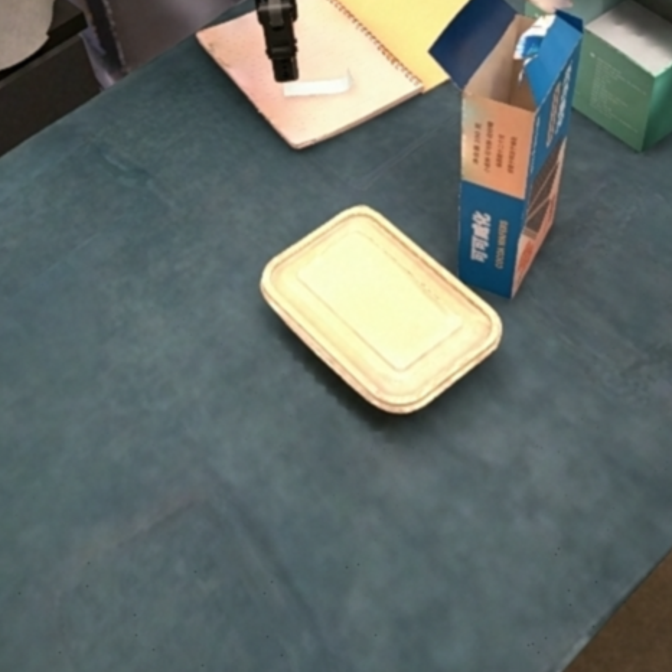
Prompt: Need depth of the surface at column 512, row 74 from the camera. No need to be exact.
Response: 32 inches

Prompt: So which is further, the surface at column 209, row 193 or the surface at column 364, row 433?
Response: The surface at column 209, row 193

Prompt: Need to know the nearer one: the surface at column 13, row 173 or the lidded food container @ column 296, row 329.
Response: The lidded food container @ column 296, row 329

Prompt: Need depth of the surface at column 302, row 277 from the camera. No need to be exact.
Response: 32 inches

Prompt: Work out how far the surface at column 476, row 279 is from the camera's viewpoint. No need to be exact.
Response: 34 inches

